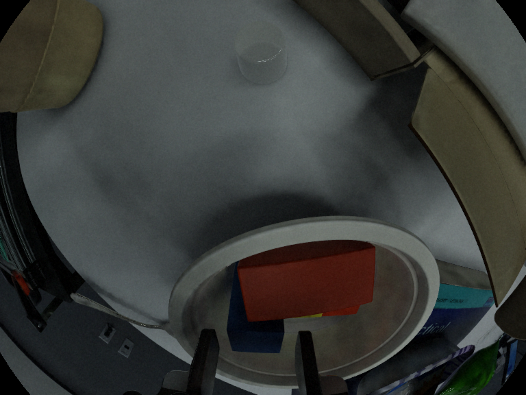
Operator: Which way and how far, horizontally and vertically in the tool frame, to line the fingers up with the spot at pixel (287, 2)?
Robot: The in-plane displacement from the gripper axis to the spot at pixel (287, 2) amounts to 1.8 centimetres right and 18.1 centimetres up.
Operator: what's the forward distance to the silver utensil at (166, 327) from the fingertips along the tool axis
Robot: It's 5.5 centimetres.
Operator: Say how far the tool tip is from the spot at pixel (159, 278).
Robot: I estimate 10.6 centimetres.
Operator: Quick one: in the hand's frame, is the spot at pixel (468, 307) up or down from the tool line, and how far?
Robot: For the arm to point straight at the spot at pixel (468, 307), its up/down shift in the end effector's frame is 3.7 centimetres down.
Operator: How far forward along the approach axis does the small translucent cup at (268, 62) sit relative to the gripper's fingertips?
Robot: The small translucent cup at (268, 62) is 2.6 centimetres ahead.
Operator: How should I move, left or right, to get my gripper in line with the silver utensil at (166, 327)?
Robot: Left.
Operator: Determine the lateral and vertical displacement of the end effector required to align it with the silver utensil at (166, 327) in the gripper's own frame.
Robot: The in-plane displacement from the gripper axis to the silver utensil at (166, 327) amounts to 10.0 centimetres left and 9.0 centimetres down.
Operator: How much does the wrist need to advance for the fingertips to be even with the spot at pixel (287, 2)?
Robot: I'd say 5.9 centimetres.
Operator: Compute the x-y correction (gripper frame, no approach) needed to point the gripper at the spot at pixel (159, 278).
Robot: The alignment correction needed for the spot at pixel (159, 278) in the gripper frame is 8.6 centimetres left and 1.7 centimetres down.
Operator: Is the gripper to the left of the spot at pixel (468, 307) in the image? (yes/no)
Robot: Yes
